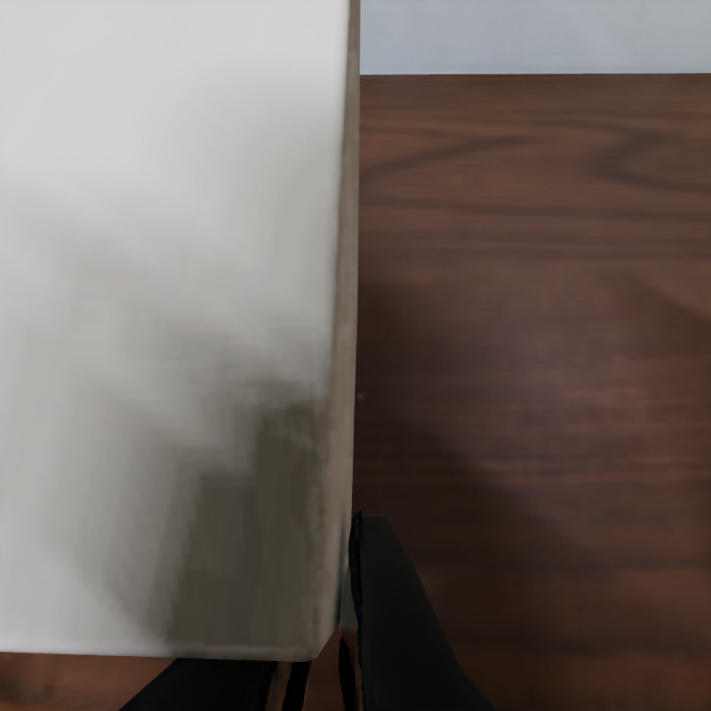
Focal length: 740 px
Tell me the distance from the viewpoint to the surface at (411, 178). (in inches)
roughly 14.4 inches
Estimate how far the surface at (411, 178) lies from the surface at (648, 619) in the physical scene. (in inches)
roughly 9.0 inches
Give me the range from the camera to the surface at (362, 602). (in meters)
roughly 0.072 meters
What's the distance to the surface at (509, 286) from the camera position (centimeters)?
roughly 31.8 centimeters
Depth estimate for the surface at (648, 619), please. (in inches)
roughly 8.9 inches
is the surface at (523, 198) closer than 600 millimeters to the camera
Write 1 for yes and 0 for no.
1
